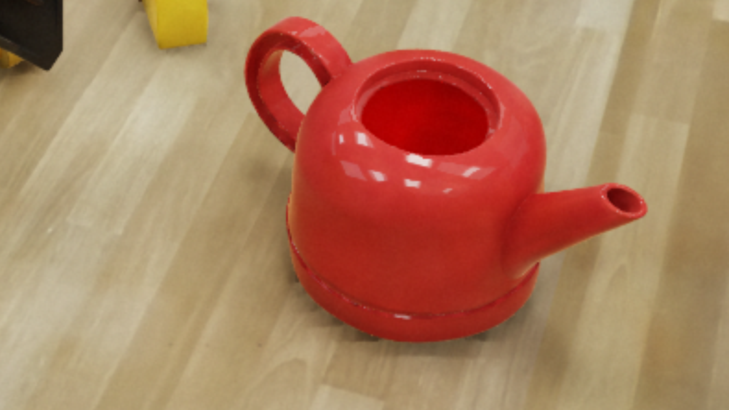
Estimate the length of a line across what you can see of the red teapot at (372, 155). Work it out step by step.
Real size ≈ 15.9 cm
Edges: (251, 48), (530, 295)
Apparent size = √((530 - 251)² + (295 - 48)²) = 373 px
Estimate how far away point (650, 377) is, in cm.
61.9
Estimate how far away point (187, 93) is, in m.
0.758
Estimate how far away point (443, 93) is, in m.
0.675
